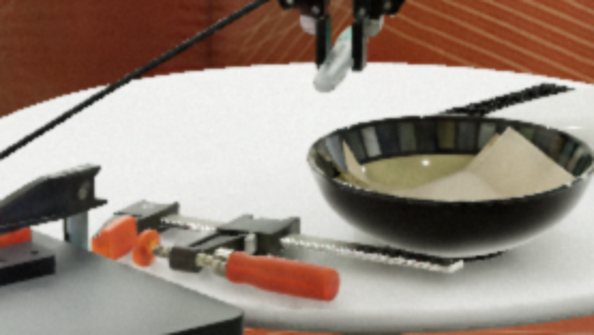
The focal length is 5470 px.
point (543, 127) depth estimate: 3.80 meters
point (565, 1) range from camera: 4.77 meters
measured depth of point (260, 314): 3.61 meters
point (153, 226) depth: 3.75 meters
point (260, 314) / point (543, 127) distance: 0.30 meters
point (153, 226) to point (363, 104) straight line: 0.37 meters
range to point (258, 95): 4.10 meters
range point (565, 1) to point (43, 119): 0.86 meters
